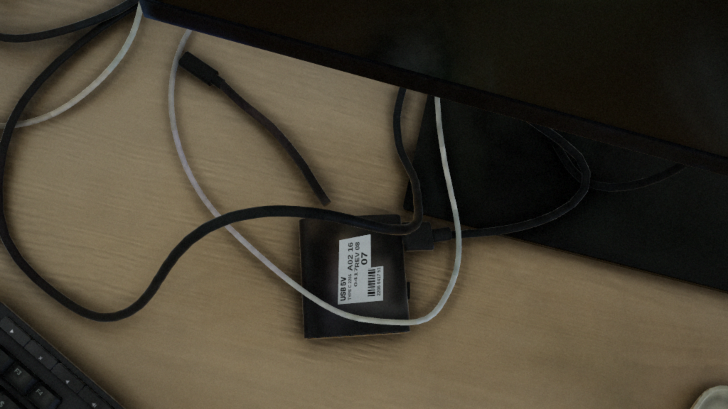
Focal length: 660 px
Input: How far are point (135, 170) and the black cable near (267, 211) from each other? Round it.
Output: 7 inches
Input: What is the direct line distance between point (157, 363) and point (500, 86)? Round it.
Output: 11 inches
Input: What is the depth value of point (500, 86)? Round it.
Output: 13 inches
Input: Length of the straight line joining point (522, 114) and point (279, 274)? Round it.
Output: 7 inches
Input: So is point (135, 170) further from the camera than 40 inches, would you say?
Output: nope
